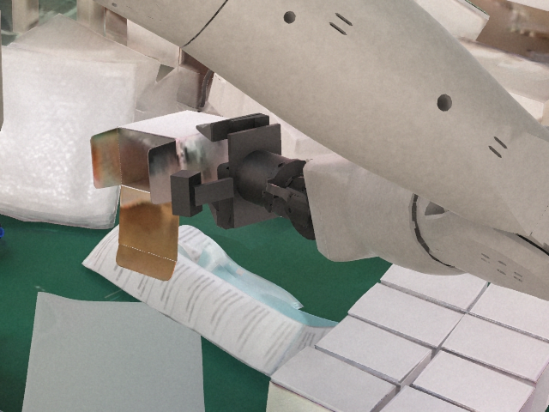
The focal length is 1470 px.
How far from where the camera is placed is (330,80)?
910mm

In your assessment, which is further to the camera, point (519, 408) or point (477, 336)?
point (477, 336)

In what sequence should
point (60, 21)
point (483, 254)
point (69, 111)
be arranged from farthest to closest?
1. point (60, 21)
2. point (69, 111)
3. point (483, 254)

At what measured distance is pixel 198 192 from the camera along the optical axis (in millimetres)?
1498

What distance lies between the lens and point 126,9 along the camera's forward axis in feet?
3.004

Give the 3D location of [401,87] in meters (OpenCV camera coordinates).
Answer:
(0.079, -0.074, 0.917)

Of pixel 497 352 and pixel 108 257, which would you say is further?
pixel 108 257

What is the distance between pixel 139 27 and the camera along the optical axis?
88.95 inches

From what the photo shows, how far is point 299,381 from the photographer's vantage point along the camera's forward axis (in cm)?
155.9

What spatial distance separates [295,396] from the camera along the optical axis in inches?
60.96

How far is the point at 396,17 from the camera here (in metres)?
0.920

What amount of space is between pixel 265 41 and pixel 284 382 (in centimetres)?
71.6

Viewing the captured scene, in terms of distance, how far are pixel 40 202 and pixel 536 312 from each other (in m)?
0.671

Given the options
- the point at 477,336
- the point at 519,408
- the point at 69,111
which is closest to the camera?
the point at 519,408

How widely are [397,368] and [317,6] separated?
29.95 inches

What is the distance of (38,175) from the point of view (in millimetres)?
1978

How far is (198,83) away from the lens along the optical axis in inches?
86.77

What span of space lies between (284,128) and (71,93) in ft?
1.086

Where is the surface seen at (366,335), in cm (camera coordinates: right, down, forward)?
(10.3, 14.4, 164.0)

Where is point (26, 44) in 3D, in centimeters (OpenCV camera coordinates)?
(-36.4, -23.7, 215.8)

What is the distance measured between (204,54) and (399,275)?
0.864 m

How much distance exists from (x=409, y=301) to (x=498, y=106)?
2.527 ft

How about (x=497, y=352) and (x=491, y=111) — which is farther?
(x=497, y=352)
